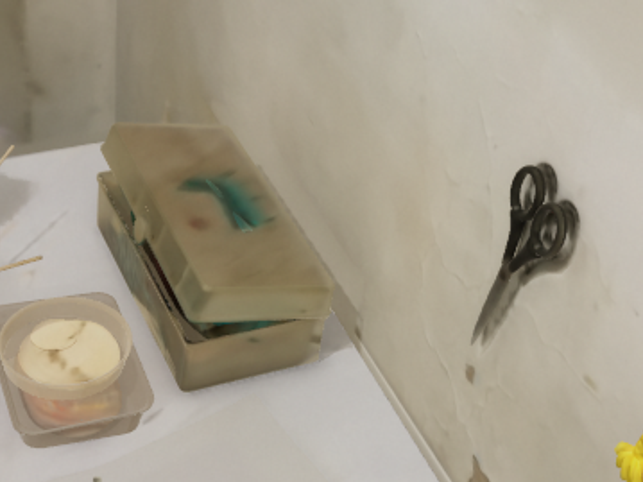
Ignore everything else; how wide is the olive-beige storage box at (163, 226)? 168 millimetres
When you look at this photo, can you tell me which of the two, the scissors at (541, 212) or the round translucent container at (52, 359), is positioned farther away from the camera that took it? the round translucent container
Measure the translucent food container at (79, 420) to the round translucent container at (52, 359), straight line. 73 millimetres
what is distance of the olive-beige storage box at (163, 226) to the camera 1246 millimetres
